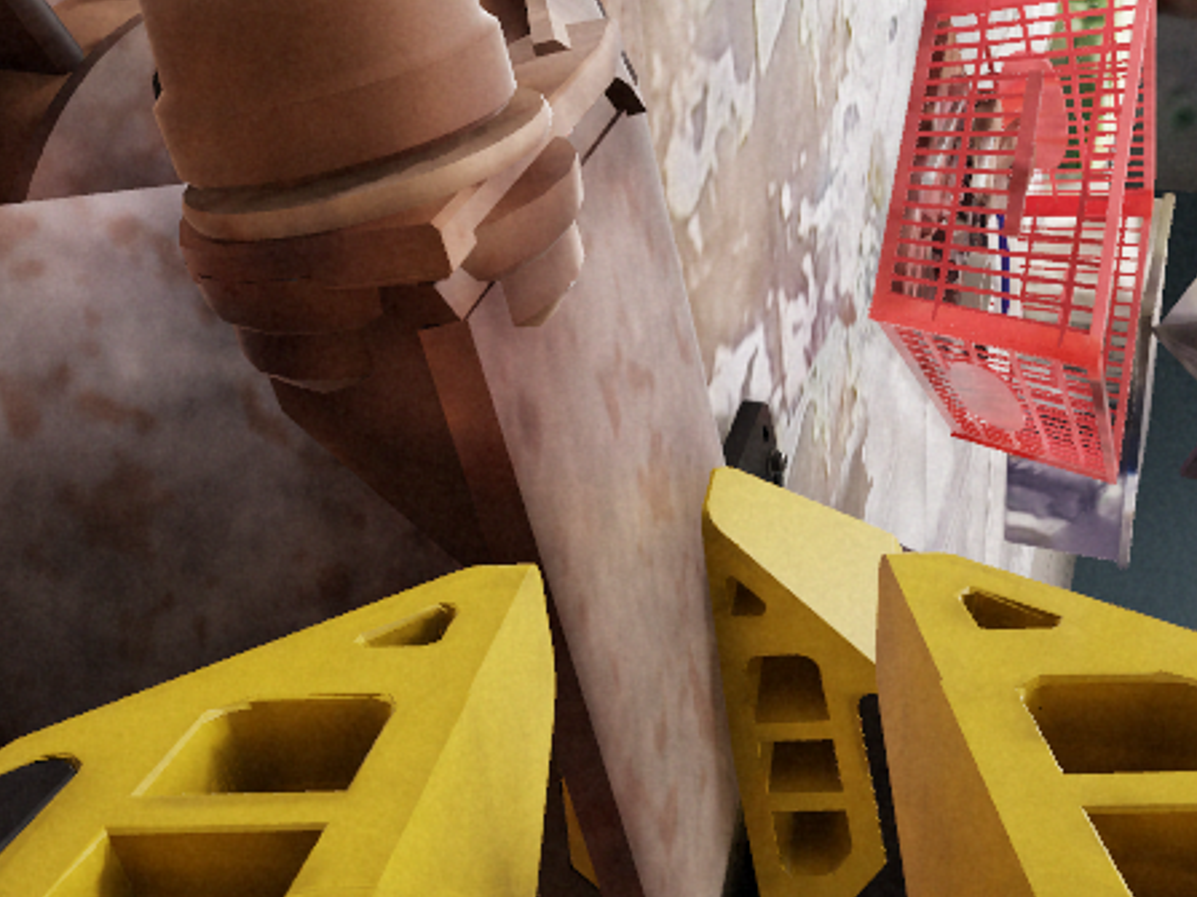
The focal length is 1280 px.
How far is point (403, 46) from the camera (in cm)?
11.5
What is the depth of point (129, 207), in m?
0.183
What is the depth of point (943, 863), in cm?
7.6
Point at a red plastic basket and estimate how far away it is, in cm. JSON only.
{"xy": [1018, 87], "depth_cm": 95.9}
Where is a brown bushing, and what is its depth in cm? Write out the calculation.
Pixel: (330, 6)
Opposite edges: (158, 78), (479, 4)
Apparent size = sqrt((479 - 158)^2 + (78 - 4)^2) = 329 px
Actual size ≈ 3.0 cm
Distance = focal length * actual size / apparent size = 1280 * 3.0 / 329 = 11.7 cm
